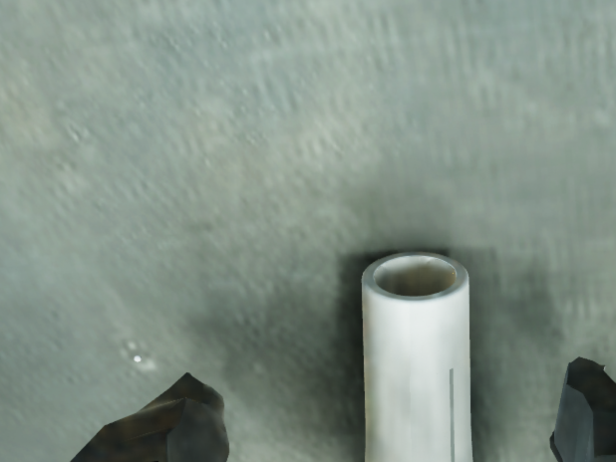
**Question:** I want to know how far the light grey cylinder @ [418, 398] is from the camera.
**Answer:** Looks like 14.4 cm.

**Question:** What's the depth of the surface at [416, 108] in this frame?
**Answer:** The depth is 13.6 cm.

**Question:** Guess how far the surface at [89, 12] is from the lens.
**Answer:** Around 13.1 cm.

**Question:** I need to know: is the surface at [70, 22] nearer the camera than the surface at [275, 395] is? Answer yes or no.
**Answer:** Yes

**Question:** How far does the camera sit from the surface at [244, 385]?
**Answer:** The depth is 16.9 cm.

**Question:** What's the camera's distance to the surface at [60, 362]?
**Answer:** 16.7 cm or so.

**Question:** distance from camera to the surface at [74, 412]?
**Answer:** It's roughly 17.4 cm from the lens.

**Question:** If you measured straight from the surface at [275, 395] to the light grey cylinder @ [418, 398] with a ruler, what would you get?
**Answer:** ~3.2 cm

